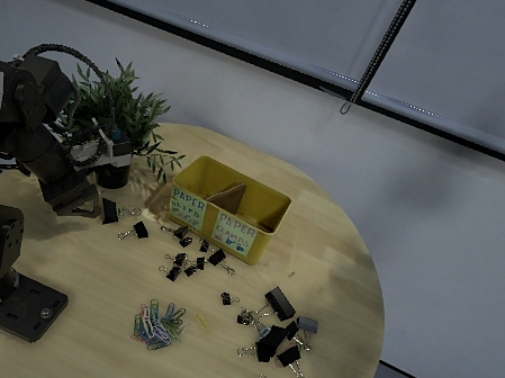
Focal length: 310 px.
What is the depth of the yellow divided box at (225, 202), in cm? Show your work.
Real size ≈ 15.6 cm
Edge pixels: (204, 240), (242, 173)
Size in pixels = √((242 − 204)² + (240 − 173)²) = 77 px
Depth = focal length × real size ÷ size in pixels = 310 × 15.6 ÷ 77 = 62.8 cm
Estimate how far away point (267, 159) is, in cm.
89.6
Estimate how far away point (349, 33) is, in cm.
66.9
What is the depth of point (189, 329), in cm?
46.7
